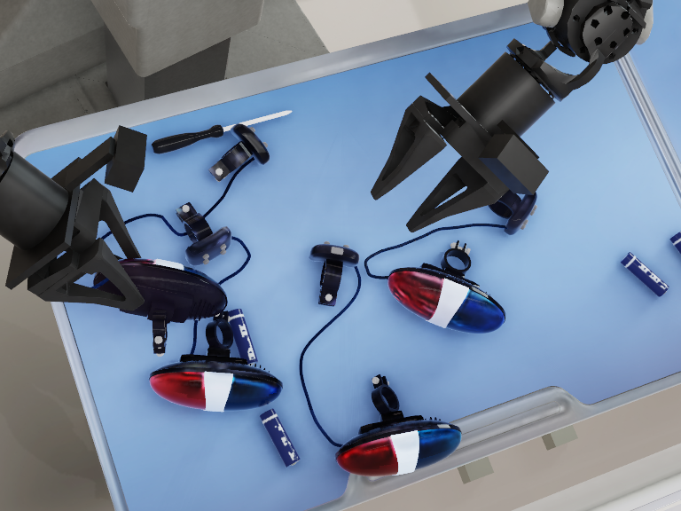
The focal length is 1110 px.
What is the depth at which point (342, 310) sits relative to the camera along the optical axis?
3.246 ft

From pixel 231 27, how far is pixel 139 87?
17.1 centimetres

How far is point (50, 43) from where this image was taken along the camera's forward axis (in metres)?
1.443

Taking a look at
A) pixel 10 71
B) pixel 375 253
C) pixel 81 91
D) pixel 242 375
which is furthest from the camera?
pixel 81 91

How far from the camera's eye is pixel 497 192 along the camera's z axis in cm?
87.8

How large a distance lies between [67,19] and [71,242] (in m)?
0.680

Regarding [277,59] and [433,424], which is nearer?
[433,424]

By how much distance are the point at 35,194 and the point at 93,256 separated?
6.2 centimetres

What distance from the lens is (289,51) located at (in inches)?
63.78

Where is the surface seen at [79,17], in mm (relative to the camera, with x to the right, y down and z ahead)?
(-339, -309, 1440)

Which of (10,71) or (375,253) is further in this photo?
(10,71)

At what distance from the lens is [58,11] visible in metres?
1.415

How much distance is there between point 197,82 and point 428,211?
58.7 centimetres

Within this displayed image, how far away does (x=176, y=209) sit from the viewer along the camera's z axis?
977 millimetres

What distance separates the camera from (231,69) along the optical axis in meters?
1.596

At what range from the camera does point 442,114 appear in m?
0.899

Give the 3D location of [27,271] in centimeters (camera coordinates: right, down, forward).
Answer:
(-23.2, 1.2, 82.3)
